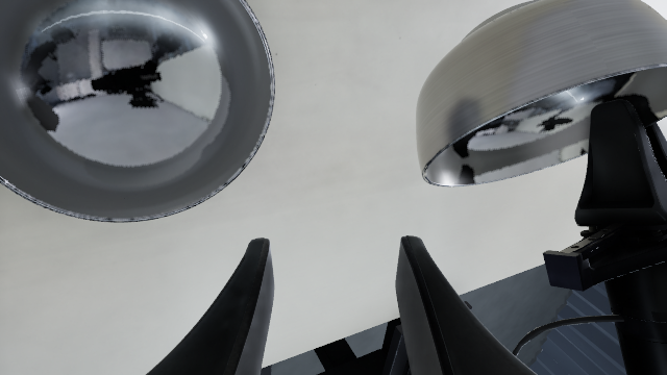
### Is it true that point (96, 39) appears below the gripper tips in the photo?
No.

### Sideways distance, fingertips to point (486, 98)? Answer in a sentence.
The lateral shift required before the jaws line up with point (486, 98) is 6.5 cm to the right.

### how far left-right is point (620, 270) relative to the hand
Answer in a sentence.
Lining my fingers up with point (620, 270) takes a sideways move of 15.1 cm to the right.

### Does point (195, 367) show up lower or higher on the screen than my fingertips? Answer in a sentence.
In the photo, point (195, 367) appears lower than the fingertips.

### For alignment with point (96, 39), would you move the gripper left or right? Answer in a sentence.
Relative to my fingers, point (96, 39) is on my left.

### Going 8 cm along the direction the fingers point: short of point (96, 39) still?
yes

